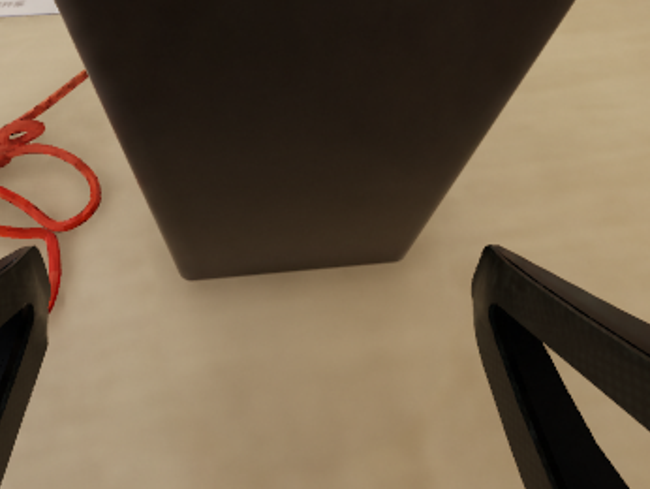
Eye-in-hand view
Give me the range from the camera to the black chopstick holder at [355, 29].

The depth is 0.067 m.

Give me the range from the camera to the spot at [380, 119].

The depth is 0.090 m.

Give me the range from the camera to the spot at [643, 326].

The depth is 0.077 m.

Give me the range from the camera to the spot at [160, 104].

The depth is 0.073 m.

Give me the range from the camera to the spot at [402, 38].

The depth is 0.072 m.

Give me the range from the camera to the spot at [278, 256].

The depth is 0.142 m.

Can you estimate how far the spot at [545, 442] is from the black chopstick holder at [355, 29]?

That's roughly 0.079 m.

